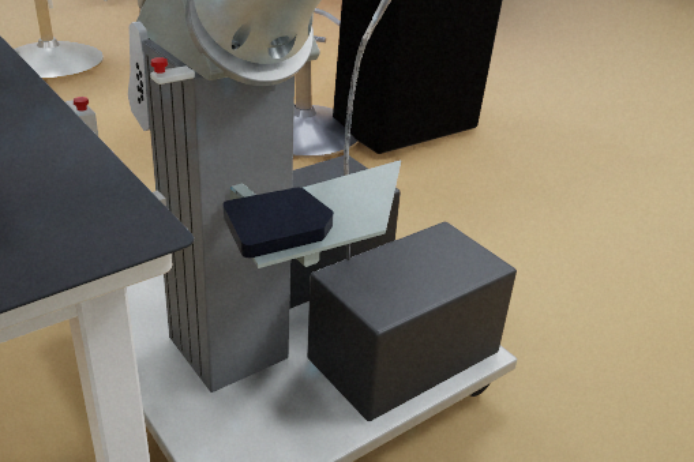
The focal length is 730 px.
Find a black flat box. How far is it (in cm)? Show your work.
Position in the image: (254, 218)
Edges: (230, 230), (332, 210)
Size in the image = sqrt((332 - 230)**2 + (230 - 210)**2) = 104 px
Real size ~ 14.1 cm
Depth = focal length * real size / size in the image = 730 * 14.1 / 104 = 99.0 cm
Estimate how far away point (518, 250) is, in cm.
188.2
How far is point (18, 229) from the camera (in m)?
0.540
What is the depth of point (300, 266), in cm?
141.4
